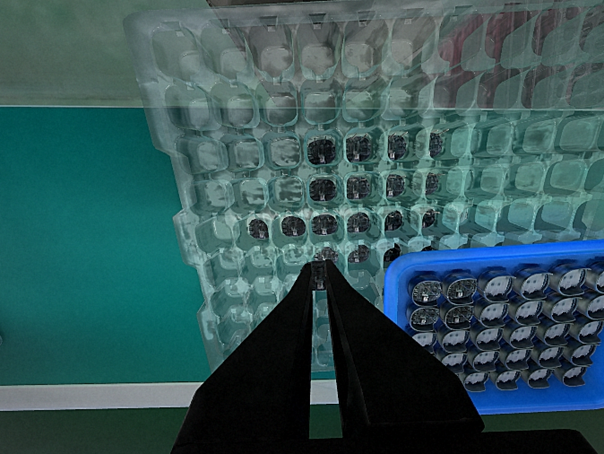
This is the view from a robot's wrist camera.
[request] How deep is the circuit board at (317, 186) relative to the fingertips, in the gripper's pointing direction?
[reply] 8.4 cm
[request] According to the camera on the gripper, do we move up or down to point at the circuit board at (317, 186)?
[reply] up
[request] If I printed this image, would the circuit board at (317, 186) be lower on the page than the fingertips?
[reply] no
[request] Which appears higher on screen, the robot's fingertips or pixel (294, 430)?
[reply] the robot's fingertips
